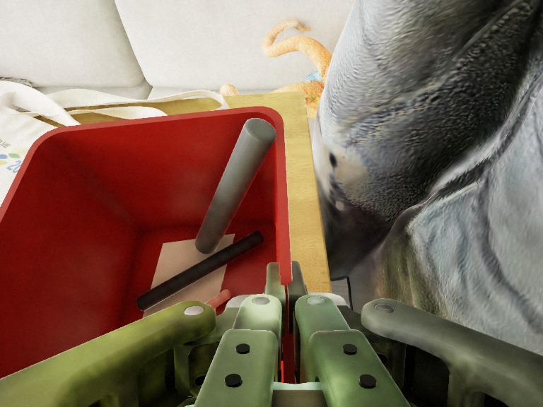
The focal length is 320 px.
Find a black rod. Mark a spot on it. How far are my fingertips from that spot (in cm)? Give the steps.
Where the fingertips would meet: pixel (282, 284), depth ≈ 13.9 cm
Black rod: pixel (210, 262), depth ≈ 20.6 cm
Forward = object depth - fingertip depth = 20.6 - 13.9 = 6.7 cm
Right of the fingertips ≈ -4.4 cm
Down from the fingertips ≈ 0.3 cm
Total distance = sqrt(forward^2 + right^2 + down^2) = sqrt(6.7^2 + (-4.4)^2 + 0.3^2) = 8.0 cm
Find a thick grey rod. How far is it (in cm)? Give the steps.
Pixel: (242, 177)
Opposite edges: (220, 180), (246, 193)
Apparent size = sqrt((246 - 220)^2 + (193 - 180)^2) = 29 px
True size ≈ 1.5 cm
Distance from the camera = focal length * true size / apparent size = 320 * 1.5 / 29 = 16.6 cm
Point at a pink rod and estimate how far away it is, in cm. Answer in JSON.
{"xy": [227, 294], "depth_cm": 19.8}
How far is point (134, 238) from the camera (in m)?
0.232
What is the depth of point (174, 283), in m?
0.201
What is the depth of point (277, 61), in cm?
106.5
